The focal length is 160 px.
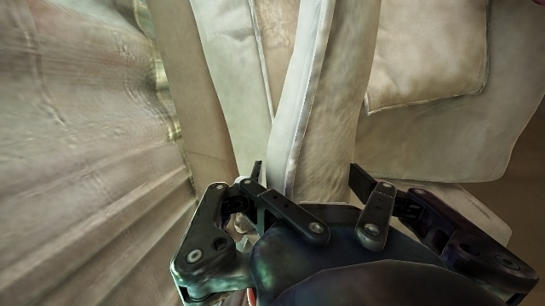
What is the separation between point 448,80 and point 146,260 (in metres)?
0.786

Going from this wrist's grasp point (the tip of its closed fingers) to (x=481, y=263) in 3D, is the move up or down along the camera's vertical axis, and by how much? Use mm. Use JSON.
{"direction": "down", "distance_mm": 32}

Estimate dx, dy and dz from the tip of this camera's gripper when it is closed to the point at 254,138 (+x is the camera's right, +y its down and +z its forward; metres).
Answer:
(-0.068, -0.040, 0.132)

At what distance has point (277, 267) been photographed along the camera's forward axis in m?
0.061

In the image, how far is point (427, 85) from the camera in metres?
0.368

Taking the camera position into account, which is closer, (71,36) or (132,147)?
(71,36)

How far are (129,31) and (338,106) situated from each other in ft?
1.422

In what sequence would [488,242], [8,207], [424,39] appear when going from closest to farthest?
[488,242] < [8,207] < [424,39]

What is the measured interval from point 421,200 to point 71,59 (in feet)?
1.522

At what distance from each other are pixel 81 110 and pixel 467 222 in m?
0.474

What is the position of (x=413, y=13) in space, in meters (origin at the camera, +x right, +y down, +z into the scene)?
(0.298, -0.296, 0.334)

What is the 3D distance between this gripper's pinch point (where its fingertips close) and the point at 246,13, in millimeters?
231

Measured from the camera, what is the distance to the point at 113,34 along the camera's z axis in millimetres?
282

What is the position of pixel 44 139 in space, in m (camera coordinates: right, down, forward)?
(-0.308, -0.018, 0.214)

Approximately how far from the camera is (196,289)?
6.2cm

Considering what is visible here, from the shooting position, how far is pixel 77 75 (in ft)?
0.861

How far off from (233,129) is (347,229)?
0.278 meters

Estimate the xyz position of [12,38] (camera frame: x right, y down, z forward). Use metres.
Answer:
(-0.308, -0.136, 0.187)

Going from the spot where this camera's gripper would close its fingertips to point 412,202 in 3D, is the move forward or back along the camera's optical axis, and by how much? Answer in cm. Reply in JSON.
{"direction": "back", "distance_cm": 6.6}

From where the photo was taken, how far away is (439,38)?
1.119ft

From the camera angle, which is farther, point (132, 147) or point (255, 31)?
point (132, 147)

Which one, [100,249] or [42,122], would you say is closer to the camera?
[42,122]

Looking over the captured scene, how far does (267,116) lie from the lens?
276mm

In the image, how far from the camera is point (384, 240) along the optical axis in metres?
0.066

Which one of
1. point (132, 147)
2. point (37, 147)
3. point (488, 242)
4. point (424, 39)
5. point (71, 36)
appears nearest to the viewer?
point (488, 242)

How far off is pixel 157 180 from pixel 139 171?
41mm

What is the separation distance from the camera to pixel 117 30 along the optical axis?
11.24 inches
